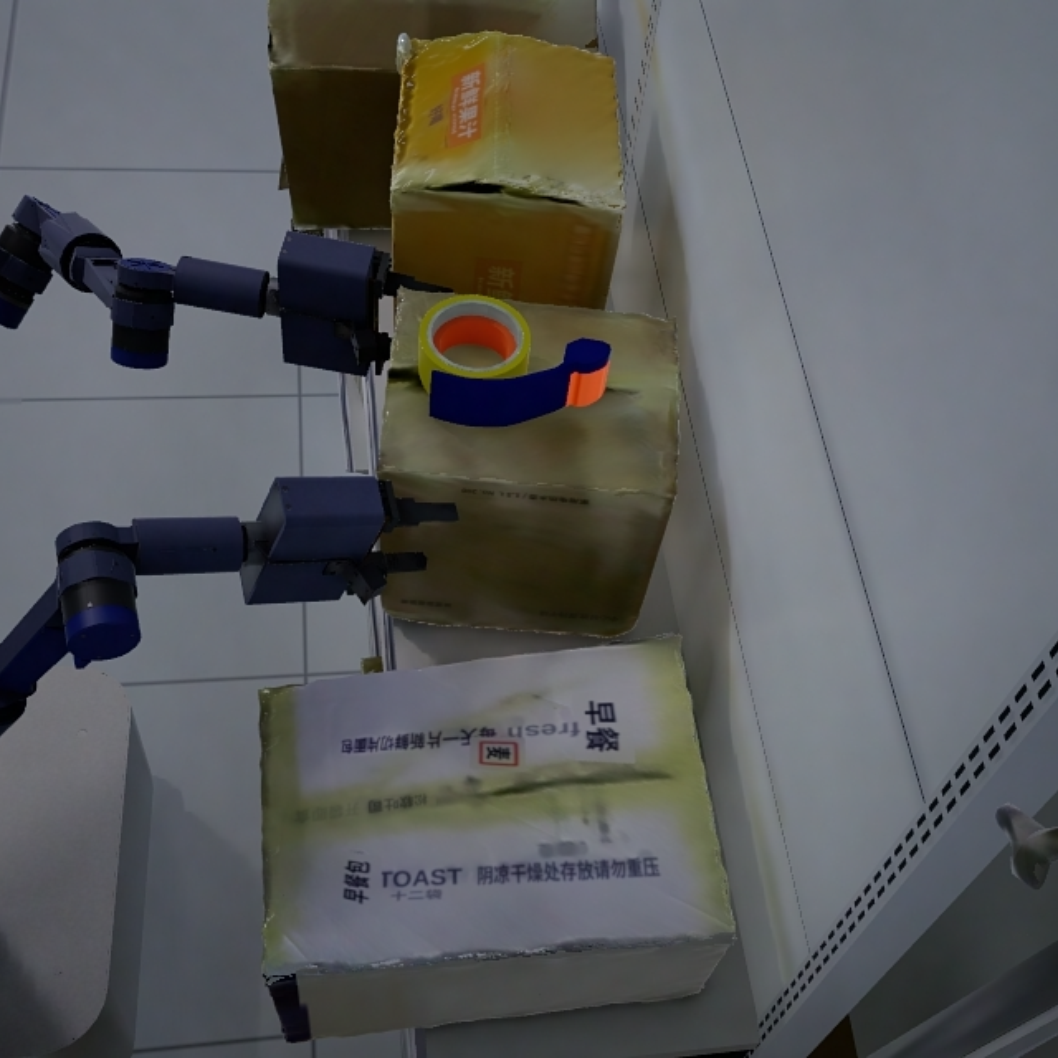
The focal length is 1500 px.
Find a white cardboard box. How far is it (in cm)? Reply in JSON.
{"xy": [442, 786], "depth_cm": 125.4}
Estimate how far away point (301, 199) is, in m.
1.713
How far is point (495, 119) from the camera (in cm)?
138.0
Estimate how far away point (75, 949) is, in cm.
192.8
